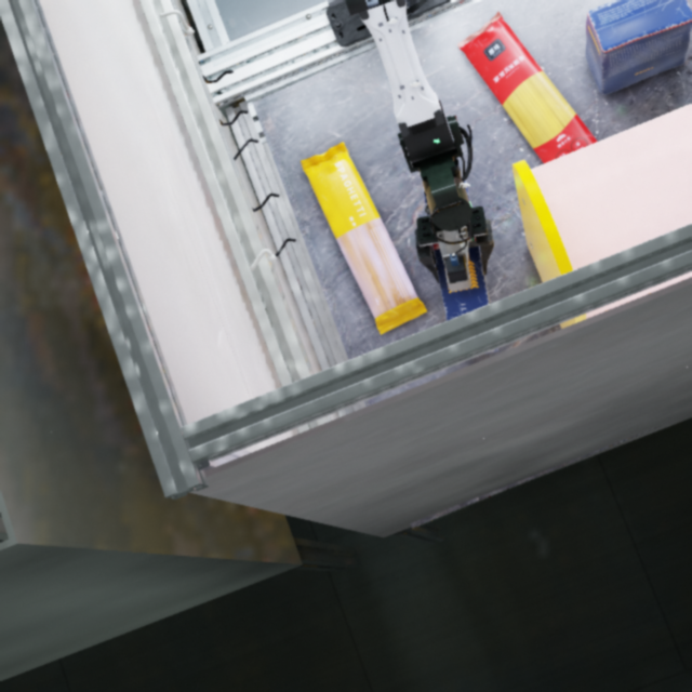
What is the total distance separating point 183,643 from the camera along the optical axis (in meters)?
3.086

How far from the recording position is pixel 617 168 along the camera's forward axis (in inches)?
75.39

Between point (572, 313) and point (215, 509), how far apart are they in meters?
0.903

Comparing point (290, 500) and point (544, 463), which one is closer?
point (290, 500)

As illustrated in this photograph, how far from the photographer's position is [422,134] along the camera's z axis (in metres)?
2.085

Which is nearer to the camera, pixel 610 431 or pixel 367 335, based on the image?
pixel 610 431

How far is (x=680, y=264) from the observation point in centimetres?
111.7

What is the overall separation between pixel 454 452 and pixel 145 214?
42.7 centimetres

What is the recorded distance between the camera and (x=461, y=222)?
82.40 inches

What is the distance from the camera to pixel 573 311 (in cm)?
112.6

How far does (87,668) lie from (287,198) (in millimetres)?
1232

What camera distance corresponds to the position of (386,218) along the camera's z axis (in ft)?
7.783

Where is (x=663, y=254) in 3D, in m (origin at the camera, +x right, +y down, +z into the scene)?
(0.241, -0.069, 1.130)

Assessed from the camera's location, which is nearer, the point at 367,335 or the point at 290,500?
the point at 290,500

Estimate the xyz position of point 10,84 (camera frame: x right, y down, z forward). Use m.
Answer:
(-0.396, -0.308, 1.751)

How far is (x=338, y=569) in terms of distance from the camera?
292.4cm

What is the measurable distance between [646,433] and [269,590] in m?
1.075

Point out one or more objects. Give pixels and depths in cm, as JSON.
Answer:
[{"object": "yellow pasta bag", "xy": [397, 308], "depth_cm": 232.1}, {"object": "red pasta bag", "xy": [500, 48], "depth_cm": 235.5}]
